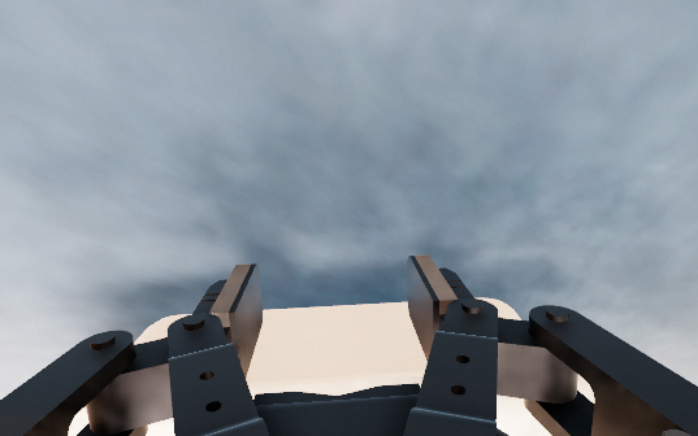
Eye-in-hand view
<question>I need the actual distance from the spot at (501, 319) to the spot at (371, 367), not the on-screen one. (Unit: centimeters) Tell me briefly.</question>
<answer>Just about 5.6 centimetres.</answer>
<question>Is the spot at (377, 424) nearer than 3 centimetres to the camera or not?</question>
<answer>no</answer>
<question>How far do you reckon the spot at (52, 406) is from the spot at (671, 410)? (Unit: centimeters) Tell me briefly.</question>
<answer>It's about 10.6 centimetres.</answer>
